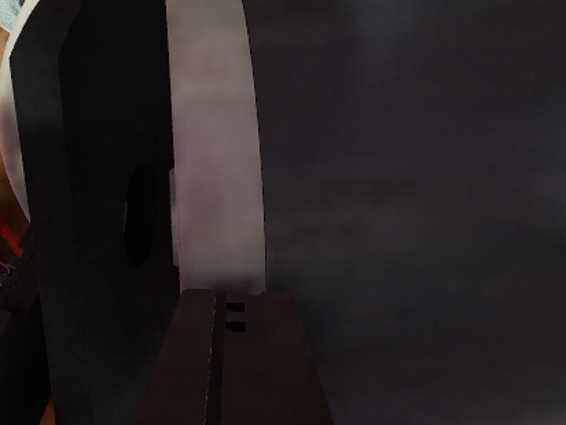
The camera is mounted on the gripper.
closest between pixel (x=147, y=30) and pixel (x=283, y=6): Pixel (x=283, y=6).
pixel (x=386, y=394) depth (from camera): 8.7 cm.
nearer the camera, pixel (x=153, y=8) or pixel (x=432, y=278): Pixel (x=432, y=278).
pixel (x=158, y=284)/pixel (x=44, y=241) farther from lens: Pixel (x=158, y=284).
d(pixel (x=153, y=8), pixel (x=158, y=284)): 6.2 cm.
